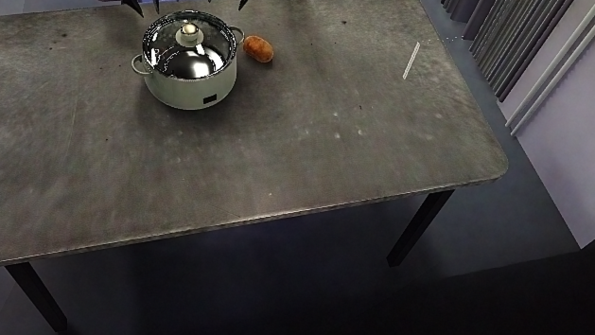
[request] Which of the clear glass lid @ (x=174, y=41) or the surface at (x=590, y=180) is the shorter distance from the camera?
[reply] clear glass lid @ (x=174, y=41)
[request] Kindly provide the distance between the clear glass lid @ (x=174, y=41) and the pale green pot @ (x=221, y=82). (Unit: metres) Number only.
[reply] 0.16
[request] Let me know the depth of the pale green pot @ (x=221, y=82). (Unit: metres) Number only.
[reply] 1.40
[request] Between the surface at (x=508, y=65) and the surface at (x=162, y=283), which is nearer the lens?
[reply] surface at (x=162, y=283)
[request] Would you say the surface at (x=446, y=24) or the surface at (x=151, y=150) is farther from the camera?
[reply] surface at (x=446, y=24)
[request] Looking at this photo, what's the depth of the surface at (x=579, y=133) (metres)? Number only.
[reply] 2.18
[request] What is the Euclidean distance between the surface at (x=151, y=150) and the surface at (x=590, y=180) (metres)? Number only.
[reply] 1.66
